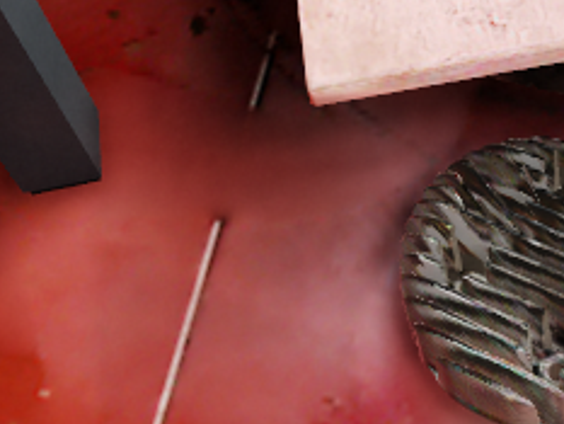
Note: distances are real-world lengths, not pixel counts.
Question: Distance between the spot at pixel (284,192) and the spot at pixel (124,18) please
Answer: About 16.3 cm

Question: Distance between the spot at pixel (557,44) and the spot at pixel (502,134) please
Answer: About 25.4 cm

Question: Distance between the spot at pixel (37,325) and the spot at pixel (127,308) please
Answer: About 4.8 cm

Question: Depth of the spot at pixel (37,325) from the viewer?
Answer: About 65.7 cm

